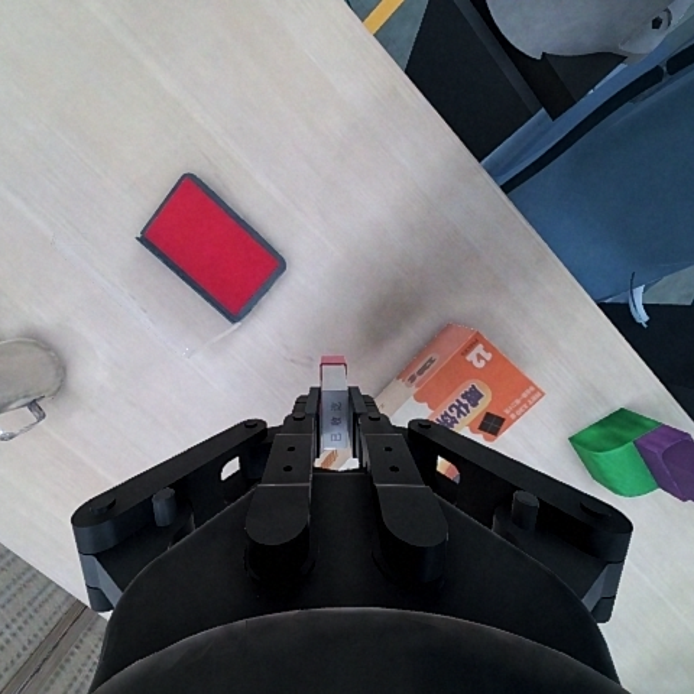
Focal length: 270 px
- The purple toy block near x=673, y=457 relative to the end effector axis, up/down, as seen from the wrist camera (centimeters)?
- Down: 7.5cm
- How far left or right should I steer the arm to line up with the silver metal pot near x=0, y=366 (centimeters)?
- Left: 30.3cm
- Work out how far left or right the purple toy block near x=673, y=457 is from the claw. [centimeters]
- Right: 29.0cm
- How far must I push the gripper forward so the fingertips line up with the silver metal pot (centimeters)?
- 9.1cm
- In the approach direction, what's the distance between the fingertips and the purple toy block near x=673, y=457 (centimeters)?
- 7.5cm
